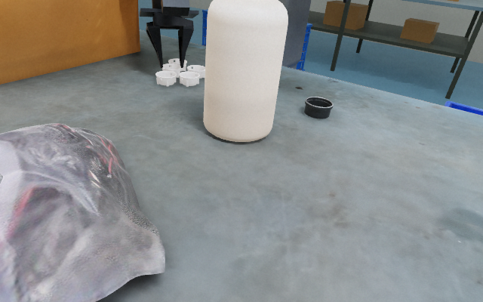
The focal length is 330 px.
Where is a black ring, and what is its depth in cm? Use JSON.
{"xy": [320, 105], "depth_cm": 57.8}
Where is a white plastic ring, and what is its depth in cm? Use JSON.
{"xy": [169, 80], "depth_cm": 61.1}
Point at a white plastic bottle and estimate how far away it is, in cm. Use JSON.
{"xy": [228, 80], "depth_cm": 41.1}
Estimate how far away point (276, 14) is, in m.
0.38
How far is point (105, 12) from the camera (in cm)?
67.1
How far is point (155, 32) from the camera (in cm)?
59.3
